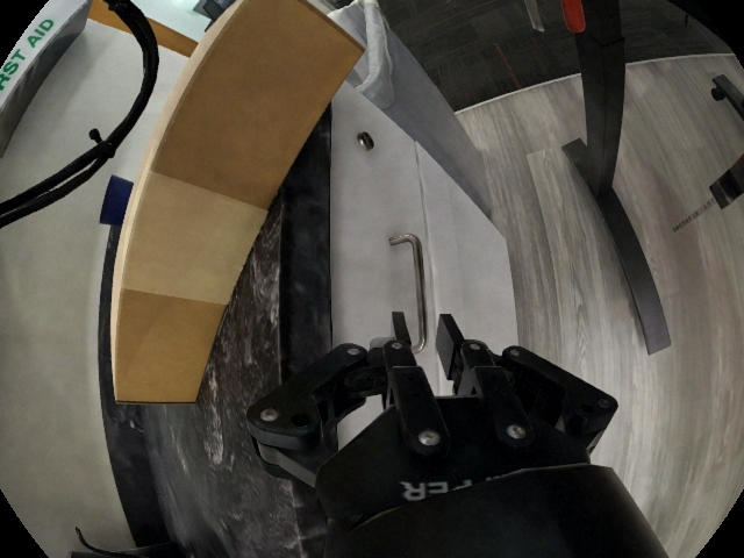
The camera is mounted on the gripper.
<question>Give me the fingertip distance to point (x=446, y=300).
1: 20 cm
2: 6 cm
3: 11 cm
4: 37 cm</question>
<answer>1</answer>
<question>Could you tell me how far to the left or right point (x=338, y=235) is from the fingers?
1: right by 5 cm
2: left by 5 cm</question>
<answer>2</answer>
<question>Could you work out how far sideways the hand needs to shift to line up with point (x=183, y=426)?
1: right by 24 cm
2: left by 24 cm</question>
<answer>2</answer>
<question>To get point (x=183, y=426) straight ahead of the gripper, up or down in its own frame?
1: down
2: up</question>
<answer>1</answer>
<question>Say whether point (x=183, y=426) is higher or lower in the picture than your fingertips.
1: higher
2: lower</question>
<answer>2</answer>
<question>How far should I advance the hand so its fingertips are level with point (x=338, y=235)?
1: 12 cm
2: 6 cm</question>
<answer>2</answer>
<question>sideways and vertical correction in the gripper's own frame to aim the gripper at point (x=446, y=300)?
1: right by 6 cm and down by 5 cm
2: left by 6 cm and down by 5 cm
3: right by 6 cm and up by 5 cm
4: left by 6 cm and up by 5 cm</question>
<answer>1</answer>
